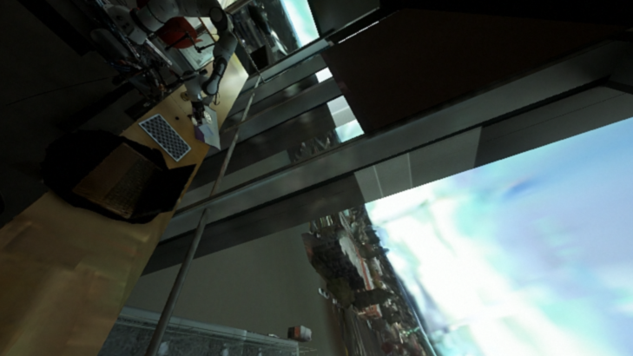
From the look of it, the laptop at (x=134, y=194) is 93 cm from the camera.
The real-world distance between the black bag at (x=69, y=168) and the checkerboard calibration board at (x=161, y=127) is approximately 60 cm.
The distance between the lens and the checkerboard calibration board at (x=161, y=127) is 126 cm.
The estimated depth of the black bag at (x=69, y=168) from the camera is 75 cm.
Of pixel (x=103, y=313) and pixel (x=148, y=83), the one in front from the camera's view is pixel (x=103, y=313).
The real-world distance between pixel (x=105, y=149) and the laptop at (x=134, y=194) is approximately 25 cm.
